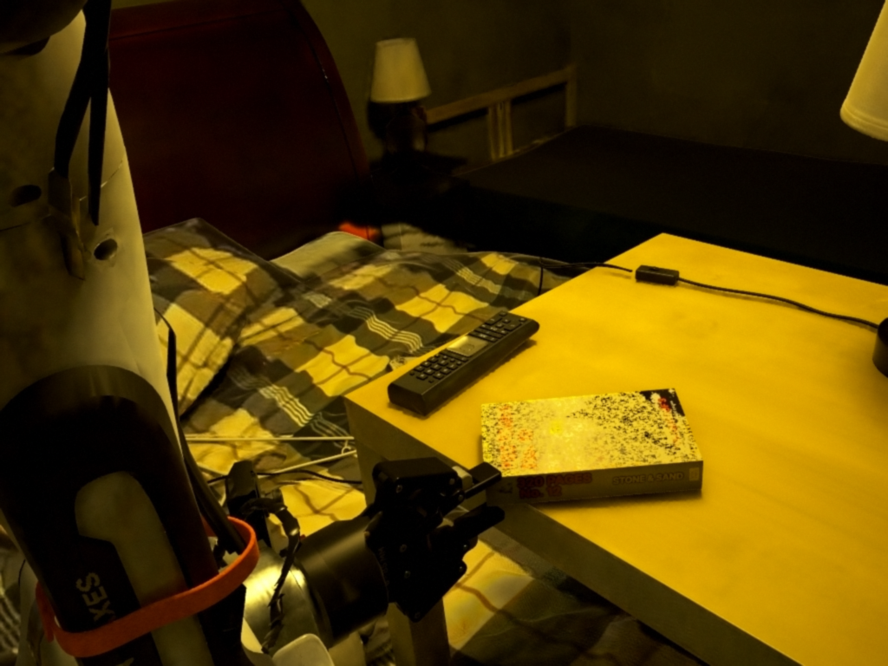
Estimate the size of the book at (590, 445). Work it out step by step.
Actual size ~ 17.0 cm
Edges: (483, 455), (694, 437)
Apparent size = sqrt((694 - 483)**2 + (455 - 437)**2) = 212 px
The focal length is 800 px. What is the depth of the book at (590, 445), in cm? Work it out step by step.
Distance from the camera = focal length * actual size / apparent size = 800 * 17.0 / 212 = 64.2 cm
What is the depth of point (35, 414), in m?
0.263
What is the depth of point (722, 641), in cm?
52.8
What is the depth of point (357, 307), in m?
1.837
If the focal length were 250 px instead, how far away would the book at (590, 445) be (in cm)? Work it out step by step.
Distance from the camera = focal length * actual size / apparent size = 250 * 17.0 / 212 = 20.0 cm
